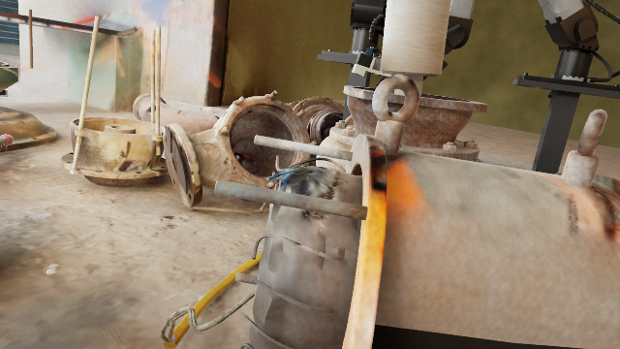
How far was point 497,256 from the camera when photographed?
12.13 inches

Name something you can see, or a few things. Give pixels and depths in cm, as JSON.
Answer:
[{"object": "round flanged housing", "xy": [124, 143], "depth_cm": 99.0}, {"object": "yellow cable", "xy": [211, 296], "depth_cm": 61.3}]

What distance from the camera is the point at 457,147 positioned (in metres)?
0.70

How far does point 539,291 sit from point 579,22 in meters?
0.76

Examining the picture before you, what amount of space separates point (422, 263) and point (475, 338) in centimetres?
6.7

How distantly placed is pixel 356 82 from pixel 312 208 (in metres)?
0.79

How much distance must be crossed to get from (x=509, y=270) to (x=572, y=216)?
0.248 feet

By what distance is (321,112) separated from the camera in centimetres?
121.1

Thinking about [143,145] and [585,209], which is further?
[143,145]

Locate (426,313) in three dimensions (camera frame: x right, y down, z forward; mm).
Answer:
(84, 100, 303)

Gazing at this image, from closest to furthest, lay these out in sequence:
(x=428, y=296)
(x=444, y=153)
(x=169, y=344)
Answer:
(x=428, y=296) < (x=169, y=344) < (x=444, y=153)

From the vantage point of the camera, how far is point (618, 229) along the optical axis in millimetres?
327

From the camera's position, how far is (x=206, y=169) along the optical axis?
0.95 m

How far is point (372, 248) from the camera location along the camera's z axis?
0.934ft

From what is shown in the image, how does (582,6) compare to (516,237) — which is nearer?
(516,237)

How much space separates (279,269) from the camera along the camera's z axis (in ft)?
1.03

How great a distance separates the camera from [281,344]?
317 millimetres

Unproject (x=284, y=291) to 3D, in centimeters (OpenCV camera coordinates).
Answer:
(-1.9, 8.7, 31.2)
